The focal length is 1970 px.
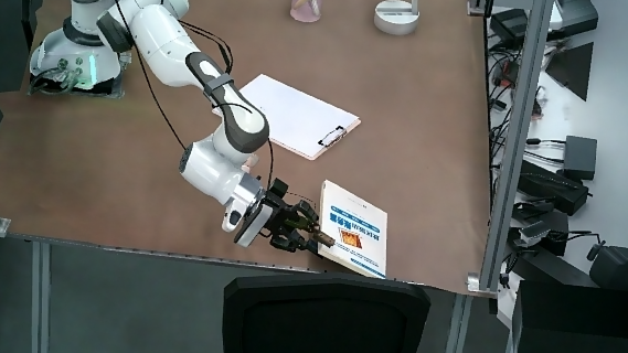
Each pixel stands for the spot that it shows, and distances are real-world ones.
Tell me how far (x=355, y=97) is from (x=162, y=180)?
0.615m

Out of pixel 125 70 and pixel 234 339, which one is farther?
pixel 125 70

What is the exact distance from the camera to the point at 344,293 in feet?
13.486

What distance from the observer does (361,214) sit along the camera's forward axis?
14.720ft

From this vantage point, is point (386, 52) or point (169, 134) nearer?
point (169, 134)

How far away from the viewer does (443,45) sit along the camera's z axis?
17.126 ft

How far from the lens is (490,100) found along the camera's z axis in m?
5.027

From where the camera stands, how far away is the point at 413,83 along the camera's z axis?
5.066 meters

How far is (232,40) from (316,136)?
0.458 metres

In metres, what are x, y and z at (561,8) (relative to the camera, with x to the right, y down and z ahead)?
(0.672, -0.458, 5.369)

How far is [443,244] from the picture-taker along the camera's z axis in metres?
4.552

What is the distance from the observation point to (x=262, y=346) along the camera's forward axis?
13.783 feet

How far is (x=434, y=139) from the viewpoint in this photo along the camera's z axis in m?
4.878

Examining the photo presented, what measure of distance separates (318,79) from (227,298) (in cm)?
110.2

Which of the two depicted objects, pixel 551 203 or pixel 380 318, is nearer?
pixel 380 318

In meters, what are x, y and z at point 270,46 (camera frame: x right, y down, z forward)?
(-0.112, -0.338, 5.136)

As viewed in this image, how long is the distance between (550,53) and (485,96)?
0.972 feet
